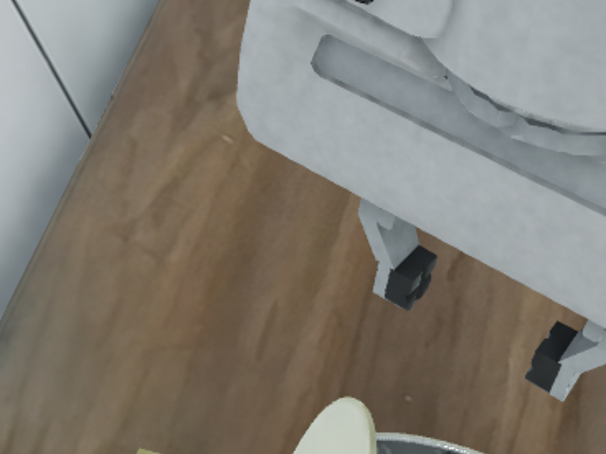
point (565,225) camera depth (cm): 27
point (347,225) behind point (446,217) (depth) (cm): 33
deeper object, point (590,182) vs point (213,352): point (213,352)
